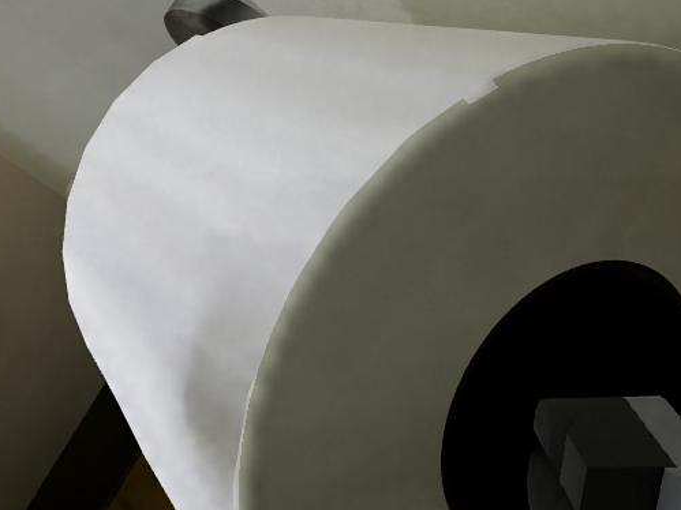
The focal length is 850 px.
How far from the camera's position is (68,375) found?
1121mm

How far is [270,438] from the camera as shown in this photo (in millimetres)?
101

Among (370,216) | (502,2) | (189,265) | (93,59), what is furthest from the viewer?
(93,59)

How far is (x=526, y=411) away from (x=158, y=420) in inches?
2.76

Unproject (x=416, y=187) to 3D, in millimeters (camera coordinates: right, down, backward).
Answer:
(9, -8, -101)

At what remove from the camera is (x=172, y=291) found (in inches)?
4.85

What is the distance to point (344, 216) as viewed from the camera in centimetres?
9.8

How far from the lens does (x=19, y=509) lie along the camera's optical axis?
1.108 metres

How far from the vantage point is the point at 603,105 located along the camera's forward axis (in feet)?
0.366

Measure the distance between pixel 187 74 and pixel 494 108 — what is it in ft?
0.258

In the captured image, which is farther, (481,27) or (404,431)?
(481,27)

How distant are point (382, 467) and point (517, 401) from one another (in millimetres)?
60

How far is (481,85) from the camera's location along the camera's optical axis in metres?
0.102

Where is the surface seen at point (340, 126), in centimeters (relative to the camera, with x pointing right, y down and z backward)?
(0.0, -1.7, -11.1)

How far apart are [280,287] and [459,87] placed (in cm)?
3.2

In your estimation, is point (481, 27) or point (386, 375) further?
point (481, 27)

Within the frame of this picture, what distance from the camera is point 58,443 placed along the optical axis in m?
1.125

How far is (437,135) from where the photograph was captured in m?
0.101

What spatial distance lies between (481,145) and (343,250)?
2.1 centimetres

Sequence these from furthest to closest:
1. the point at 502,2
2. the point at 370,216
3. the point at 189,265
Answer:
the point at 502,2 > the point at 189,265 > the point at 370,216

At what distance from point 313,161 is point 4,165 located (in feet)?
3.348

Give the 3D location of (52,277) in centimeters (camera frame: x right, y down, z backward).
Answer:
(-37.7, 2.9, -108.9)

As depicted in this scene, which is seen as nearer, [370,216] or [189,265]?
[370,216]
